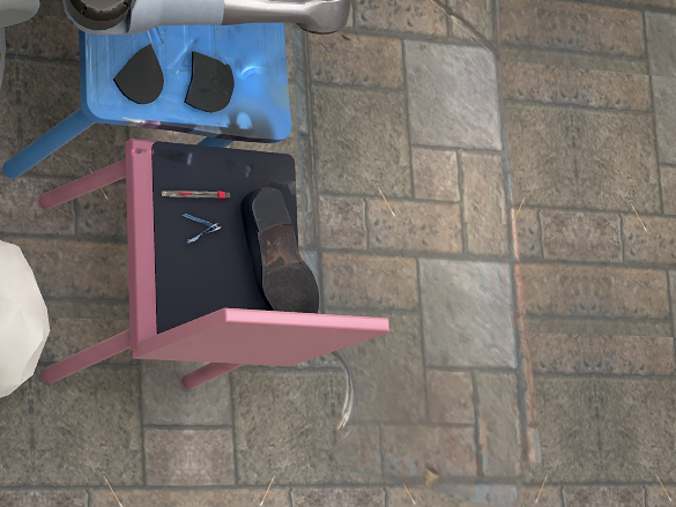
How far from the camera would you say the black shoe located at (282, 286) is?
4.33 metres
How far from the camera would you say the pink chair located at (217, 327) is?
3.98 metres
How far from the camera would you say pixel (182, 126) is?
4.31 metres
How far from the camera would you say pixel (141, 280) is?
4.25 metres
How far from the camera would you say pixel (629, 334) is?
5.31 metres
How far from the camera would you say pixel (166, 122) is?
4.30 metres
